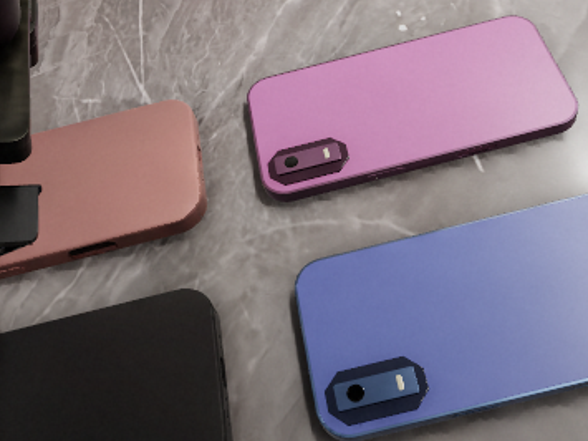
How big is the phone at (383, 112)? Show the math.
True span ≈ 14.7 cm
Opposite edges: (255, 145), (558, 68)
Span in pixels = √((558 − 255)² + (145 − 68)²) = 313 px
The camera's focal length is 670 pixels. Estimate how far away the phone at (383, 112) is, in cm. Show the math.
Depth = focal length × true span / span in pixels = 670 × 14.7 / 313 = 31.5 cm
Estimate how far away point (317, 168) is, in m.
0.302
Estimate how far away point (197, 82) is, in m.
0.356
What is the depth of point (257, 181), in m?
0.314
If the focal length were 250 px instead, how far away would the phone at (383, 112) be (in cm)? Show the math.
Depth = focal length × true span / span in pixels = 250 × 14.7 / 313 = 11.7 cm
